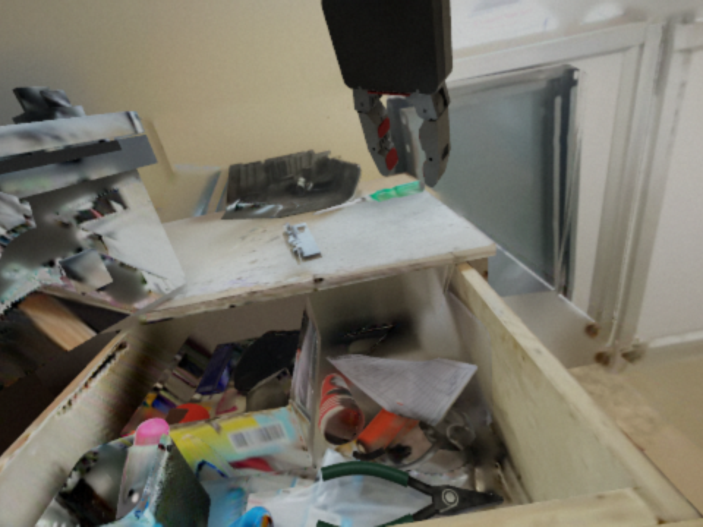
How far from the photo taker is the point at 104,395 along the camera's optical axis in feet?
1.040

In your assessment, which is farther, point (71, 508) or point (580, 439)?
point (71, 508)

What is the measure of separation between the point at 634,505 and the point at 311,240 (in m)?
0.387

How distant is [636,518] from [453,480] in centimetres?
19.2

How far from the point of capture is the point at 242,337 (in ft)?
1.715

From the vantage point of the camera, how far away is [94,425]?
30.0 cm

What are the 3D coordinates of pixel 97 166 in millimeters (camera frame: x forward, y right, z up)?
(310, -243, 93)

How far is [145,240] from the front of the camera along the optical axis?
0.360 m

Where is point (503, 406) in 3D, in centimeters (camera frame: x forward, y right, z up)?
(30.4, 13.7, -12.9)

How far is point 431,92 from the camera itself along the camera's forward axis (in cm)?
40.2

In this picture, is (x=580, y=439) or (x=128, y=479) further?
(x=128, y=479)

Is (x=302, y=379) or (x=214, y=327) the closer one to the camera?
(x=302, y=379)

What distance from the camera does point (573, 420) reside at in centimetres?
19.1

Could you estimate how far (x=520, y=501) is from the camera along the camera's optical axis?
28.1 centimetres

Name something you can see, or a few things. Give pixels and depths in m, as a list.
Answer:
- white paper sheet (441, 388): 0.367 m
- green screwdriver (409, 186): 0.587 m
- dark printer panel (276, 192): 0.762 m
- pliers (456, 499): 0.271 m

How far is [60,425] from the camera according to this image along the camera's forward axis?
0.269 meters

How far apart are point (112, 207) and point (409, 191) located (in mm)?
436

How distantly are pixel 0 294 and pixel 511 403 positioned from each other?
43.3 centimetres
